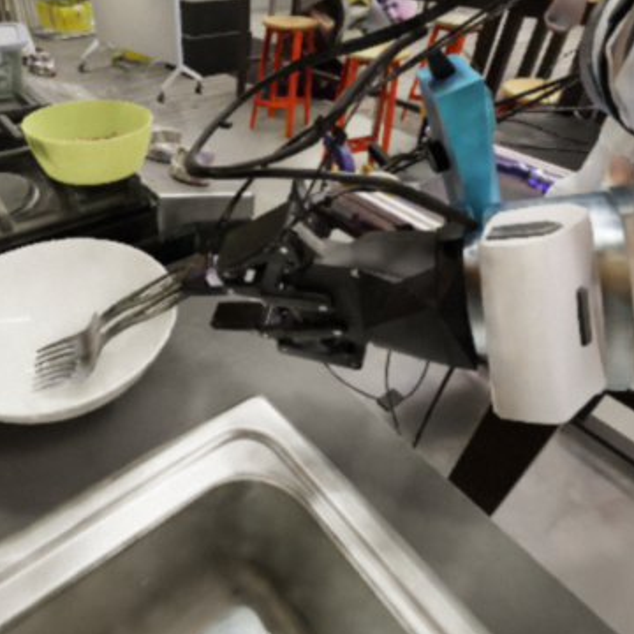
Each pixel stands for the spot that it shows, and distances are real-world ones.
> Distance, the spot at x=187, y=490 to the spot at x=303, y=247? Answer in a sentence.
The real-world distance between the spot at x=187, y=490 and the spot at x=303, y=247 is approximately 18.0 centimeters.
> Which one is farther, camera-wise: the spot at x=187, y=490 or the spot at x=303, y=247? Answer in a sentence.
Of the spot at x=187, y=490 and the spot at x=303, y=247, the one farther from the camera is the spot at x=187, y=490.
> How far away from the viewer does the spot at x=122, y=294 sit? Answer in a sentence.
The spot at x=122, y=294 sits 36.7 centimeters from the camera.
